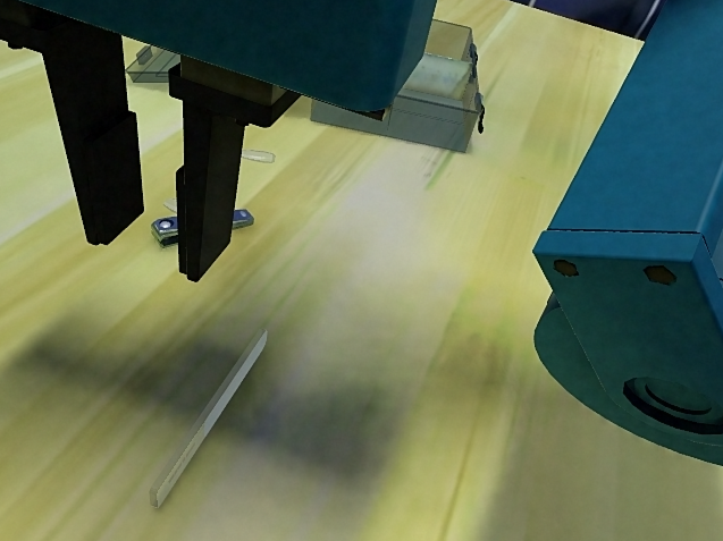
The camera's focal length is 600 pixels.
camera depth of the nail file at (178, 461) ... 221mm
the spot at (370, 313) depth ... 314mm
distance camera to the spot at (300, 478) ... 237mm
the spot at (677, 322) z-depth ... 116mm
